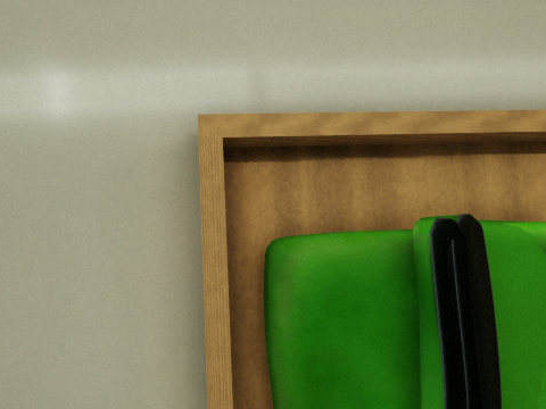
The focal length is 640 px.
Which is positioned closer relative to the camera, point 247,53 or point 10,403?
point 10,403

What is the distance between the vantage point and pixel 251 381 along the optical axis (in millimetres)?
221

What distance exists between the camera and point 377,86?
0.810 ft

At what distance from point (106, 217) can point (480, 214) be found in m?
0.138

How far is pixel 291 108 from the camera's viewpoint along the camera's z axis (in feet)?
0.794

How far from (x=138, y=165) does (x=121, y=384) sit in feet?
0.256

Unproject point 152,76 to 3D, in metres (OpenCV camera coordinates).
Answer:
(-0.045, -0.048, 0.238)

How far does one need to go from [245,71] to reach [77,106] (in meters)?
0.063

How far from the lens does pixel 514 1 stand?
257 millimetres

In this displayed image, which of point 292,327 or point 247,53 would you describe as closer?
point 292,327

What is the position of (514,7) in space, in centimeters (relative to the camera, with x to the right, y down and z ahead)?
(9.9, -8.1, 25.7)

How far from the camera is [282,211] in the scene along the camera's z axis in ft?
0.752

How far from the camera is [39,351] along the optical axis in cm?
22.3

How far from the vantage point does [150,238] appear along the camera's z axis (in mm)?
231

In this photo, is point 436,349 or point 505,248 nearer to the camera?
point 436,349

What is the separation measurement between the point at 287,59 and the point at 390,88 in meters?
0.042

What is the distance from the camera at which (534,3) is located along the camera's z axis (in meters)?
0.258

